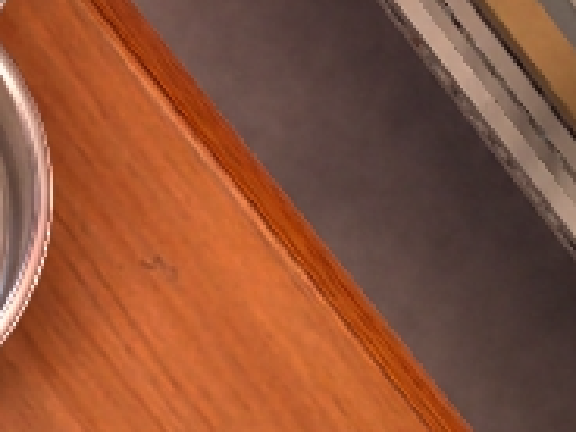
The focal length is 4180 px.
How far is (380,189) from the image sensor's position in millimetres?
1502

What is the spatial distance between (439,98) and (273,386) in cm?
67.5

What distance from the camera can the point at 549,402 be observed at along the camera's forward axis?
4.901ft

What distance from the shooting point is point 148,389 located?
33.06 inches

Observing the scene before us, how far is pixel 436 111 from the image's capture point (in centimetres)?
151.0

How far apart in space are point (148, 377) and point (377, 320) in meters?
0.049

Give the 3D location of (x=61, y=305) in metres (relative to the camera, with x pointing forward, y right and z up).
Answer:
(0.841, -0.046, -0.018)

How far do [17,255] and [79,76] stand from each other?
40mm

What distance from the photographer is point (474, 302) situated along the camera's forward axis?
1.498 metres

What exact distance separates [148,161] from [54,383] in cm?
5.0

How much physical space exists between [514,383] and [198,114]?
65.1 cm

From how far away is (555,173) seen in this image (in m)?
1.372

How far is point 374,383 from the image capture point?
845 millimetres

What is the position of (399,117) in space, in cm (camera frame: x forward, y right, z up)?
(150.8, 4.0, 3.6)

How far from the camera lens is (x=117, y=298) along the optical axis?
843 millimetres

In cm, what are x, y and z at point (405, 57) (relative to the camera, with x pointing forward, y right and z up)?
(151.3, 4.2, 5.7)

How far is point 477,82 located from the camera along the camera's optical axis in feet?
4.488
